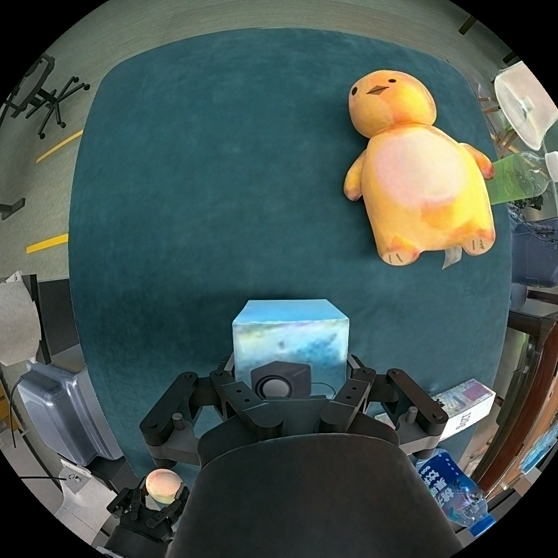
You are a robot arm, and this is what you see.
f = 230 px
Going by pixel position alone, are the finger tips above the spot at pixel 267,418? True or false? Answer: true
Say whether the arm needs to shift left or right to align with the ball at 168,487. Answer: left
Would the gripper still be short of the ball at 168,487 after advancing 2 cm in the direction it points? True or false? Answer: false
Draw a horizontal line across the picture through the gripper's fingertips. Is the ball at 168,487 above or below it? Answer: below
